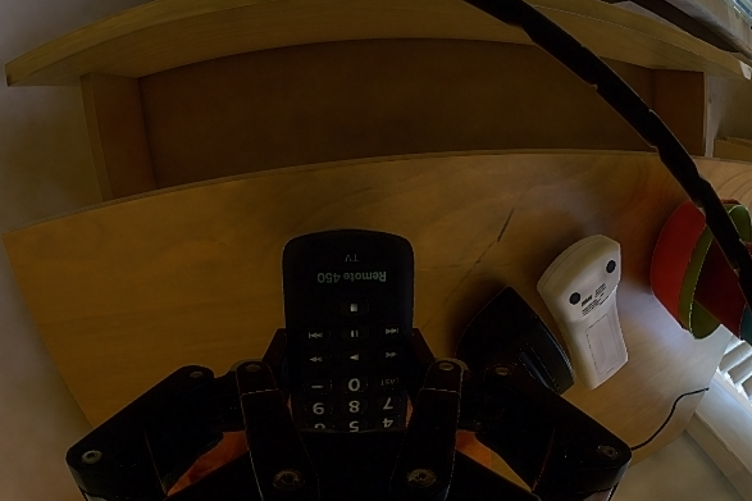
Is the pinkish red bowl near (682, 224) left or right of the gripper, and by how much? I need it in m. 0.26 m right.
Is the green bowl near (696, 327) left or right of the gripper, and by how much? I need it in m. 0.31 m right.
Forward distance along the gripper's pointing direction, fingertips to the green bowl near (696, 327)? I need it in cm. 5 cm.
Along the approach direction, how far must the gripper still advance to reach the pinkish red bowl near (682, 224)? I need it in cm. 5 cm.
